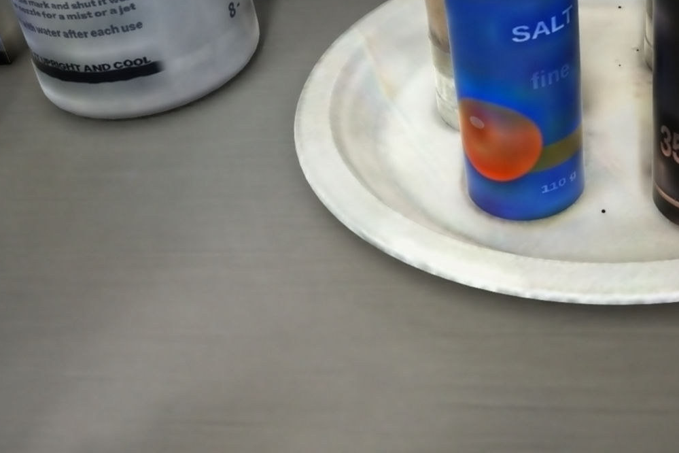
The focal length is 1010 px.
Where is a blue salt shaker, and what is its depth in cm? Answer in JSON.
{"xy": [535, 37], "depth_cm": 29.3}
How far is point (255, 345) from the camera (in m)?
0.31
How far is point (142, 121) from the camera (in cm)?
42.6
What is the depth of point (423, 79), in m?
0.41
